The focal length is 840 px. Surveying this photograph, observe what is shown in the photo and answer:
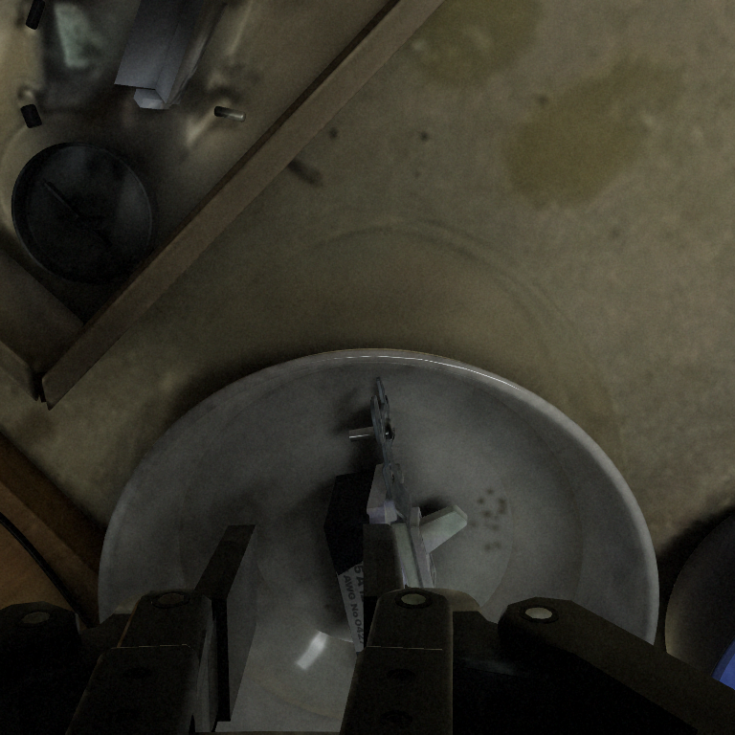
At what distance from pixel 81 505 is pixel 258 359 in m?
0.076

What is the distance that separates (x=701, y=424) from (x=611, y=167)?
0.080 meters

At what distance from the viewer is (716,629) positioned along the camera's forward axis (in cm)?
22.1

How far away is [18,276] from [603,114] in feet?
0.543

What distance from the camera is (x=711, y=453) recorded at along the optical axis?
0.249 m

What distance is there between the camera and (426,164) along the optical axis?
228 mm

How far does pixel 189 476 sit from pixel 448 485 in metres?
0.076

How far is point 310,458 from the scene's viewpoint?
0.252 m

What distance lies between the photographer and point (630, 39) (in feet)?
0.709

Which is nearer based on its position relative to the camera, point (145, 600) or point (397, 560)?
point (145, 600)

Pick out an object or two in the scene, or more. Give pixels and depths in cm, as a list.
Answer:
- round black lid (74, 221): 23.2 cm

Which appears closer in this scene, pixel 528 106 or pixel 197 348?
pixel 528 106

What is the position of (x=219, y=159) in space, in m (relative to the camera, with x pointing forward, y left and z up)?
(0.227, 0.040, 0.056)

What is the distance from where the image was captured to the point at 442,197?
9.06 inches

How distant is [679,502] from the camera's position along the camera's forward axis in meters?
0.254

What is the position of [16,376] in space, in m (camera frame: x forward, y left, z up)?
(0.207, 0.087, -0.002)

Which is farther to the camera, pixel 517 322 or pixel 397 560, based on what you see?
pixel 517 322

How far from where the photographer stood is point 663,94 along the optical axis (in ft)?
0.721
